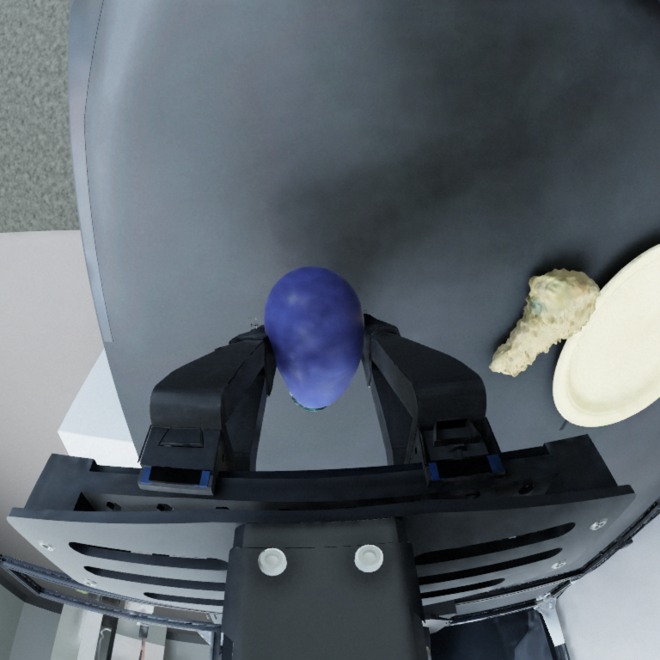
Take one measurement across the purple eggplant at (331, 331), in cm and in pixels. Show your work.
Physical size ≈ 3.5 cm
Endpoints: (273, 351), (364, 320)
Apparent size = √((364 − 273)² + (351 − 320)²) = 96 px
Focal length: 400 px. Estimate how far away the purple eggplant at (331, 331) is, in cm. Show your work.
Distance from the camera = focal length × physical size ÷ apparent size = 400 × 3.5 ÷ 96 = 14.6 cm
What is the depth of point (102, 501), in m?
0.082
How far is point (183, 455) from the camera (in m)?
0.087
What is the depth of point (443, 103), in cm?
16.4
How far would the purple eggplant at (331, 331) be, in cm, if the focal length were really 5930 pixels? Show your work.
Distance from the camera = focal length × physical size ÷ apparent size = 5930 × 3.5 ÷ 96 = 216.2 cm
